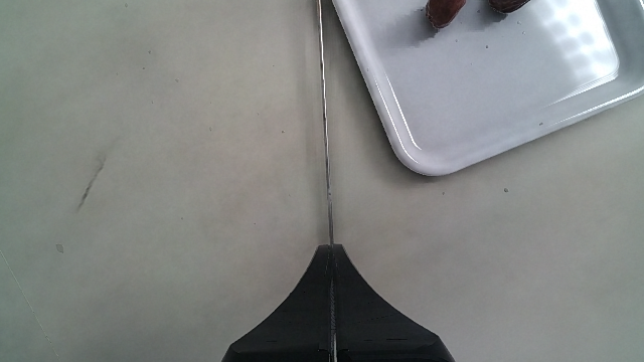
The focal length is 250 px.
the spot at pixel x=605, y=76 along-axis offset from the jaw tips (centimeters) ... 9.5
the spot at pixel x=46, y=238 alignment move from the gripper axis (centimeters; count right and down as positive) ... (-21.6, +2.9)
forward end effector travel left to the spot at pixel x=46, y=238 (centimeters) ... 6.8
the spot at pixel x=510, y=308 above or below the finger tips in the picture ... below
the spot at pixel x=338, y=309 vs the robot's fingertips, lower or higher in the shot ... lower
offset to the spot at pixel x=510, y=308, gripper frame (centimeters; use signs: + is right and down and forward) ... (+13.4, +7.3, +4.6)
